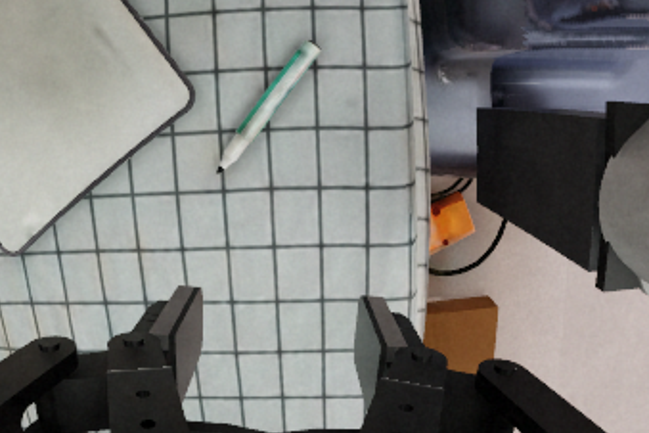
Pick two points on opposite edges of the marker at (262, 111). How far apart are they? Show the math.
Real span ≈ 12.2 cm
Opposite edges: (216, 173), (313, 44)
Span in the image = sqrt((313 - 216)^2 + (173 - 44)^2) = 161 px
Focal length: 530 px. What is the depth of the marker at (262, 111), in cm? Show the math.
Distance = focal length * real span / span in the image = 530 * 12.2 / 161 = 40.2 cm
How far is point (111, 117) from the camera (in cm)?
39.1
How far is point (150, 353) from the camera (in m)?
0.108
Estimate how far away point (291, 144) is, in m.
0.405
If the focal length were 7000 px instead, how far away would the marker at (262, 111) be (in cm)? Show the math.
Distance = focal length * real span / span in the image = 7000 * 12.2 / 161 = 530.4 cm
